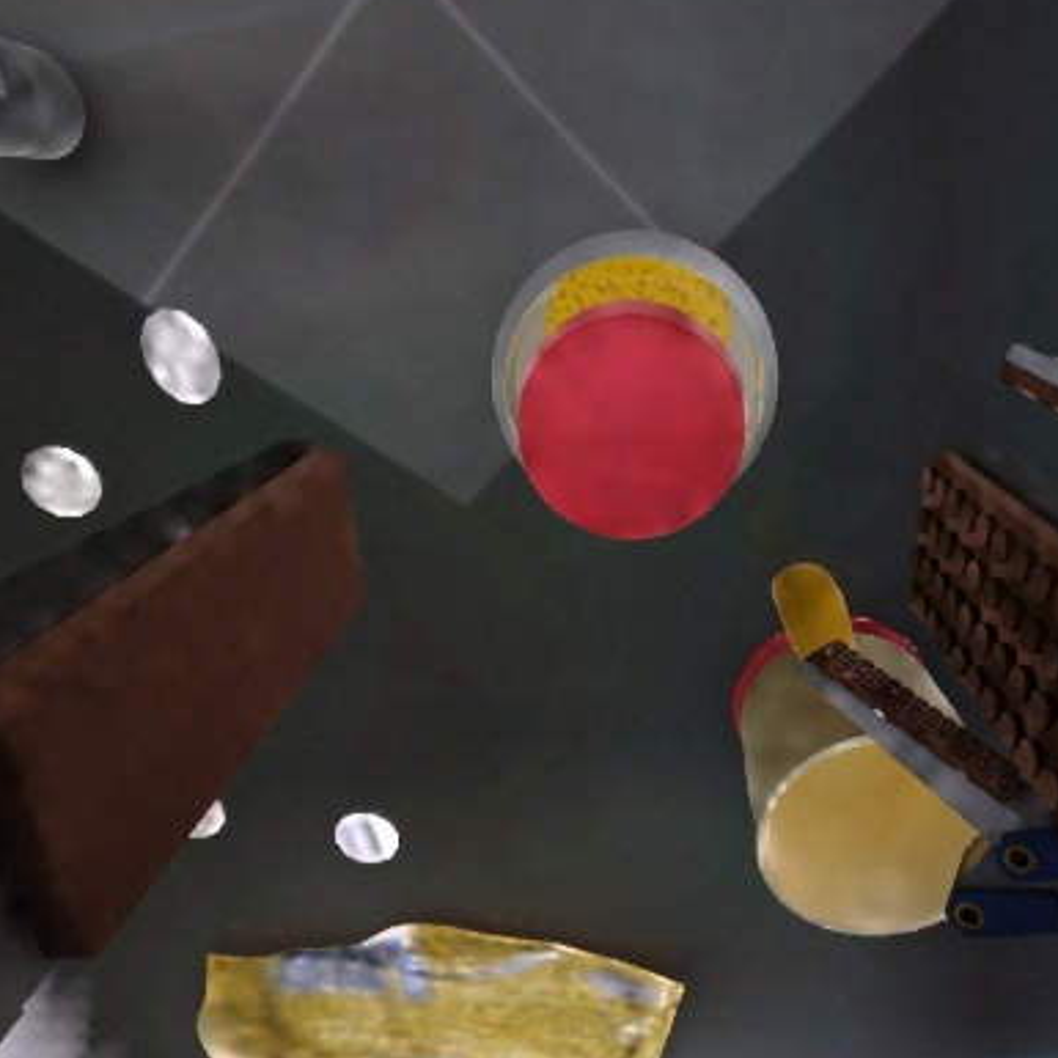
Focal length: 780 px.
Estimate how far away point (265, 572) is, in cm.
7.3
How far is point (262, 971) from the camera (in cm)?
41.0
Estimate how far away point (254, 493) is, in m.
0.076
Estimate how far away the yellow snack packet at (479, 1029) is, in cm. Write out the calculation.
Real size ≈ 24.9 cm
Opposite edges: (206, 995), (661, 1053)
Size in the image = √((661 − 206)² + (1053 − 995)²) = 459 px
Depth = focal length × real size ÷ size in the image = 780 × 24.9 ÷ 459 = 42.3 cm
